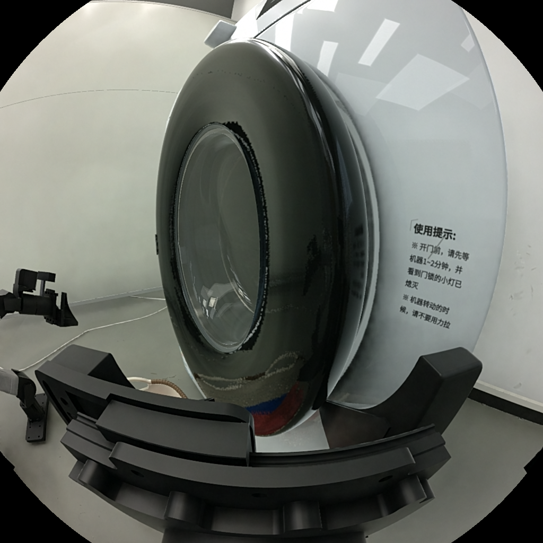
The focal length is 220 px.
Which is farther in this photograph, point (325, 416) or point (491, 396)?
point (491, 396)

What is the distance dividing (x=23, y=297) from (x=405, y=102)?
2.504ft

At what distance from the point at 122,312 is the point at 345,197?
1.290m

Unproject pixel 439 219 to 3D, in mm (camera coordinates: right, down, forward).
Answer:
(75, -23, 79)

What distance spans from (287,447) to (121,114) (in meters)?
1.451

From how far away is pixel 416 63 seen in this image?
0.062m

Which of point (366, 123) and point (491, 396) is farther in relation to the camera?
point (491, 396)

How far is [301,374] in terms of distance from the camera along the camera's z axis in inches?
4.21

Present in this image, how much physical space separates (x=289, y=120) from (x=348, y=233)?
61 millimetres

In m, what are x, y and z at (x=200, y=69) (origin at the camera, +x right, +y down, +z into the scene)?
(-0.083, -0.235, 0.177)

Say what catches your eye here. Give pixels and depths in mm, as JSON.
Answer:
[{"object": "pale grey block", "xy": [225, 33], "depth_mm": 187}, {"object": "black washing machine door", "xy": [273, 130], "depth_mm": 103}]

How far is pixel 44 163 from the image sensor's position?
61.0cm

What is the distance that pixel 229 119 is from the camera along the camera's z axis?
0.167 m

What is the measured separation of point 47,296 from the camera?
1.387 ft

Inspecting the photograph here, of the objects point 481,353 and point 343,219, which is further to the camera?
point 481,353

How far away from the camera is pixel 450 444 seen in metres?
0.325

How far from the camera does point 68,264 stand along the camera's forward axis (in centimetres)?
82.9

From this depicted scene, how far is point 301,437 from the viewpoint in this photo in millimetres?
188
